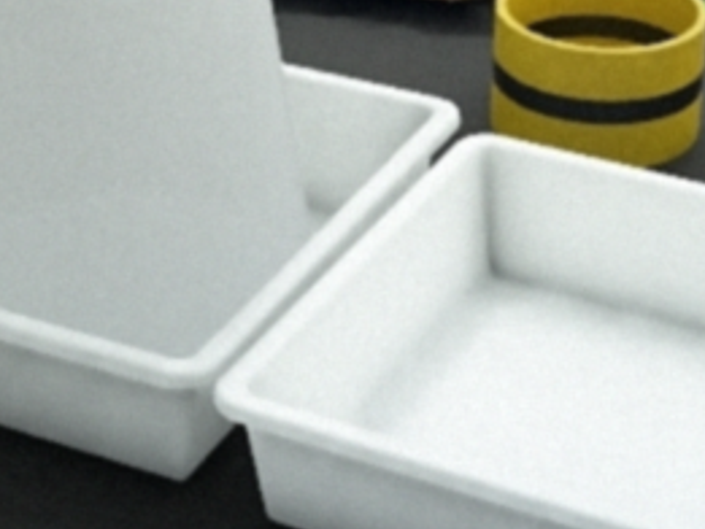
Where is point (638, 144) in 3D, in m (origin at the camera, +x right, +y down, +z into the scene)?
(0.108, -0.046, 0.793)

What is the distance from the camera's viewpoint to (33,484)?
0.628m

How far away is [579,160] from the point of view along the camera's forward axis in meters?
0.700

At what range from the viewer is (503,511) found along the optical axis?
0.560 m

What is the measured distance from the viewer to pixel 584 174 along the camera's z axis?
69.8cm

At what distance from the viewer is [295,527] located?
0.608 m

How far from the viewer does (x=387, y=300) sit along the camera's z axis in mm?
660

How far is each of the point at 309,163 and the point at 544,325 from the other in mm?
114

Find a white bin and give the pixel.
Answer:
[592, 317]

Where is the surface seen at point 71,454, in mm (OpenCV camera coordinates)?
(-85, 58, 640)

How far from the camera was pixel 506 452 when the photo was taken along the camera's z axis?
25.13 inches

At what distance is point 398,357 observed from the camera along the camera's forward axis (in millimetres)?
671
